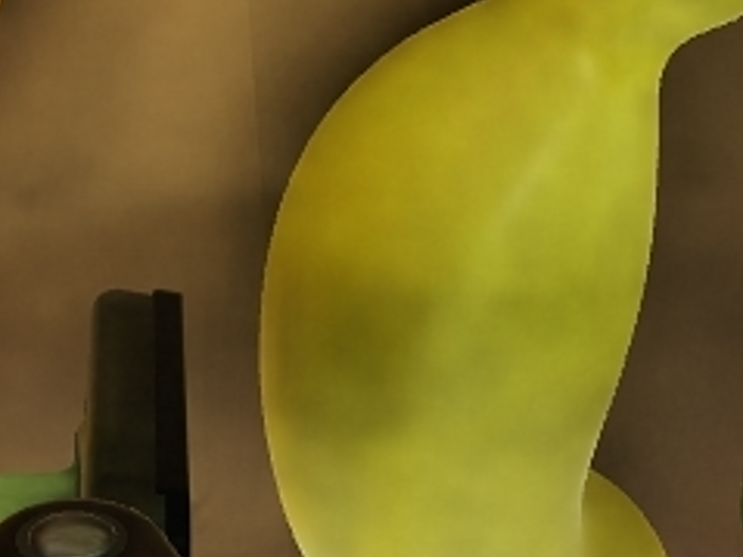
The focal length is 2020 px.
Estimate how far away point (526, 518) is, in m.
0.164
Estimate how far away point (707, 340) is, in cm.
19.8
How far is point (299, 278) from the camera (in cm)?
16.3
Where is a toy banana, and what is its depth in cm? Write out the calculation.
Pixel: (439, 468)
Edges: (283, 194), (649, 255)
Apparent span = √((649 - 283)² + (255 - 194)²) = 371 px
Physical span ≈ 3.0 cm
Distance = focal length · physical span / apparent span = 2020 · 3.0 / 371 = 16.3 cm
